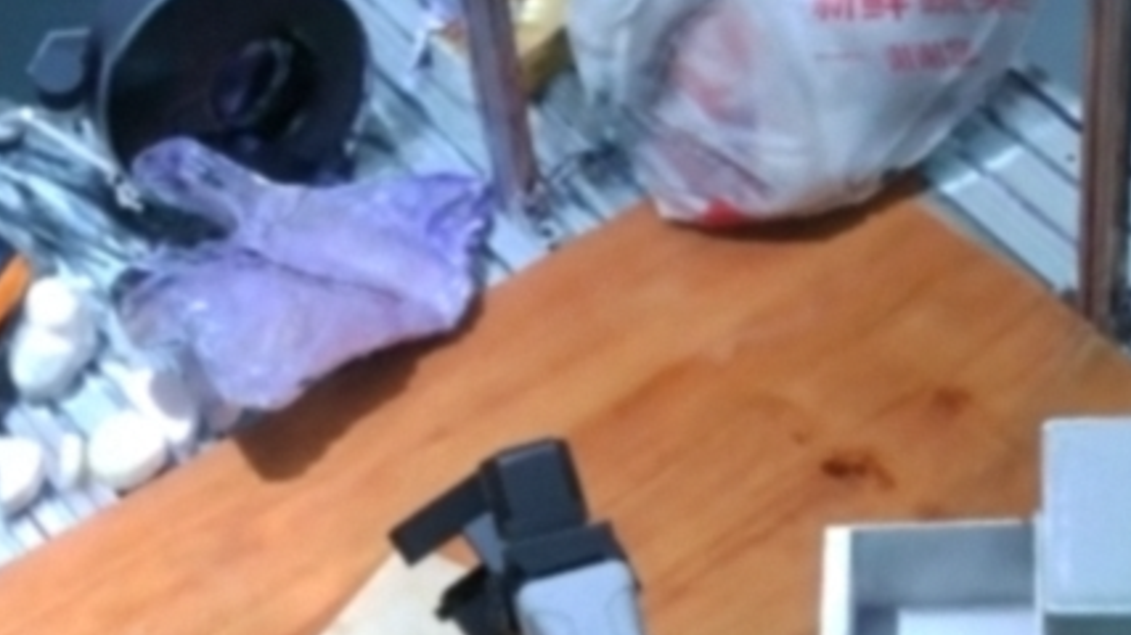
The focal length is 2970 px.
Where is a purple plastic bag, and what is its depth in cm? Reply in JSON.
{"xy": [287, 292], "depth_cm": 222.8}
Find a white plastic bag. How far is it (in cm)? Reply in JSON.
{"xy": [750, 11], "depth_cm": 229.6}
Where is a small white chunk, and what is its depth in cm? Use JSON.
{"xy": [160, 390], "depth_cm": 230.4}
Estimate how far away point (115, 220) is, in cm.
245.5
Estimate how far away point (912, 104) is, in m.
2.312
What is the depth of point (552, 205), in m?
2.386
